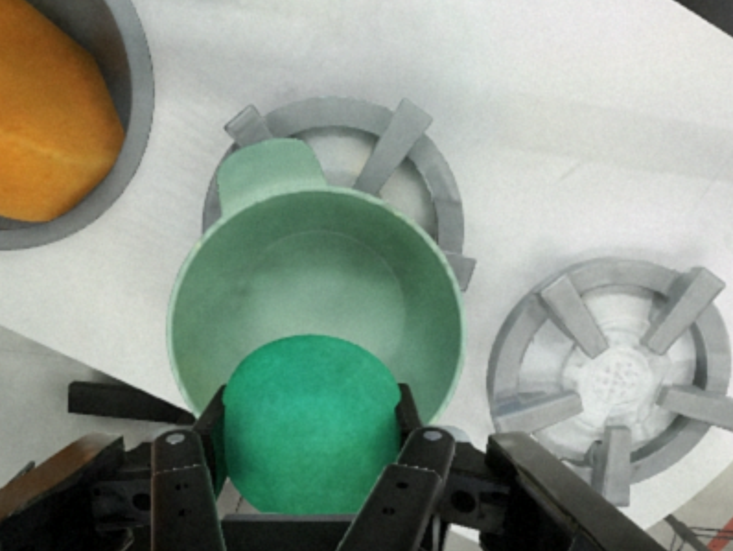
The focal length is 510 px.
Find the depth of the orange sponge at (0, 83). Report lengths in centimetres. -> 22.4 cm.
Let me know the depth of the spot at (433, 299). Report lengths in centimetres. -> 22.9 cm.
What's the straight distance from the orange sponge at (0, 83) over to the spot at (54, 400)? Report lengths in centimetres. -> 116.5 cm.
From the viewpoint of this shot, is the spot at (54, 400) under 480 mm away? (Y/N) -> N.
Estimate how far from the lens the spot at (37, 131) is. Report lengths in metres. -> 0.225 m.
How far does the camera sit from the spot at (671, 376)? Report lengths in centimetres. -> 28.0 cm.
